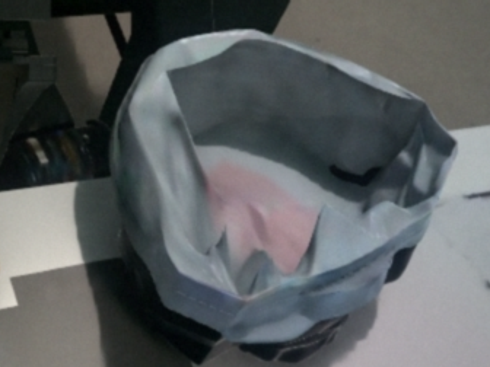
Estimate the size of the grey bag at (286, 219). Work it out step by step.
Physical span ≈ 26.5 cm
Edge pixels: (110, 131), (400, 276)
Span in pixels = √((400 - 110)² + (276 - 131)²) = 324 px
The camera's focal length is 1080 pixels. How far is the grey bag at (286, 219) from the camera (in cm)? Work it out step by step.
Depth = focal length × physical span / span in pixels = 1080 × 26.5 / 324 = 88.3 cm
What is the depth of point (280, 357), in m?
0.886
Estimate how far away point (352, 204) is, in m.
1.012
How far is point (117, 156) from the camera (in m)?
0.861
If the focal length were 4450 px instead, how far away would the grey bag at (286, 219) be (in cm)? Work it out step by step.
Depth = focal length × physical span / span in pixels = 4450 × 26.5 / 324 = 364.0 cm
